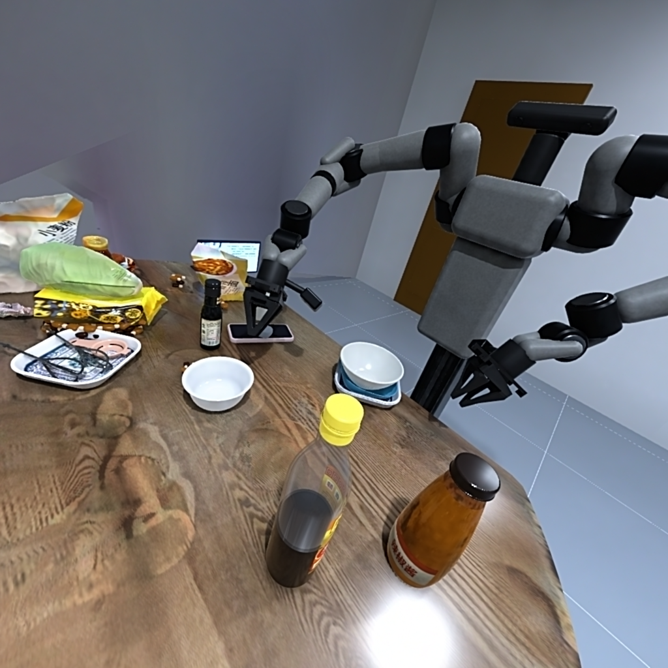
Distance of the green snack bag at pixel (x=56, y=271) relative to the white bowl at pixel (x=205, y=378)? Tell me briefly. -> Straight line: 13.8 inches.
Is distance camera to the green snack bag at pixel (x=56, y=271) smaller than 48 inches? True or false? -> true
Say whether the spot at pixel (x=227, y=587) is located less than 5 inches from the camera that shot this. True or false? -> false
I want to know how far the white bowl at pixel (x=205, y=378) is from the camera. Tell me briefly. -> About 21.8 inches from the camera.
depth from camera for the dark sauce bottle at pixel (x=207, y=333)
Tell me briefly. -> 24.7 inches or so.
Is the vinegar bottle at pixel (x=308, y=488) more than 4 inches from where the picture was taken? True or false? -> true
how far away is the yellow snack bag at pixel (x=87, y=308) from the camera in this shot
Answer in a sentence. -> Its depth is about 22.8 inches.
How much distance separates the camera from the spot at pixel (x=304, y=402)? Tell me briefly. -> 23.1 inches from the camera.
